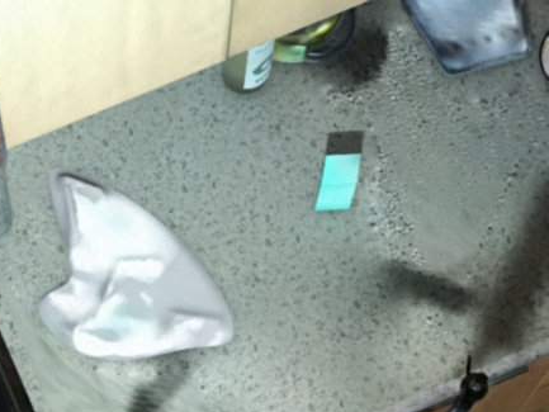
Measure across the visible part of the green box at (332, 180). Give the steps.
Actual size: about 4.8 cm
Edge pixels: (319, 179), (356, 184)
Size in the image = sqrt((356 - 319)^2 + (184 - 179)^2) = 37 px
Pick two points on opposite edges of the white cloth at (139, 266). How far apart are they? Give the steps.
Actual size: about 19.9 cm
Edge pixels: (131, 359), (145, 210)
Size in the image = sqrt((145 - 131)^2 + (359 - 210)^2) = 150 px
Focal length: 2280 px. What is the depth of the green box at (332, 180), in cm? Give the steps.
Distance = focal length * actual size / size in the image = 2280 * 4.8 / 37 = 295.8 cm
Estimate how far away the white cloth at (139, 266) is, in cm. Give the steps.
Distance = focal length * actual size / size in the image = 2280 * 19.9 / 150 = 302.5 cm
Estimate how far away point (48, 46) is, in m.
2.147
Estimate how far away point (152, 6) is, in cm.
216.5
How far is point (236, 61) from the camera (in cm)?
289.8
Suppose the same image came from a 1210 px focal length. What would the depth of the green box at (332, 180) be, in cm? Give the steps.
Distance = focal length * actual size / size in the image = 1210 * 4.8 / 37 = 157.0 cm
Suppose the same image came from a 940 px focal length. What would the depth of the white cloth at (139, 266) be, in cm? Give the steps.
Distance = focal length * actual size / size in the image = 940 * 19.9 / 150 = 124.7 cm
